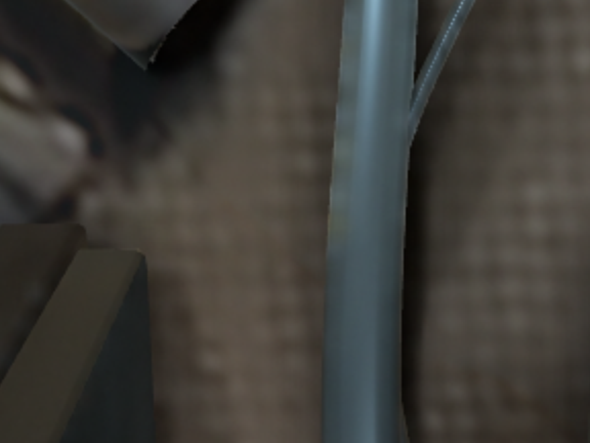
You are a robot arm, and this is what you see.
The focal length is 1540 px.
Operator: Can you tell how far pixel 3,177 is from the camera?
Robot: Approximately 77 millimeters
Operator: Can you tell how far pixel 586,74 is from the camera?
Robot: Approximately 74 millimeters
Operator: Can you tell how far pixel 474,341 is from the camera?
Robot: Approximately 76 millimeters
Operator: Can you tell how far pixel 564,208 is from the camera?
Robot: Approximately 75 millimeters
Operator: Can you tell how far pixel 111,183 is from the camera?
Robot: Approximately 76 millimeters
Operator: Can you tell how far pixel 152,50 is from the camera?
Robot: Approximately 72 millimeters
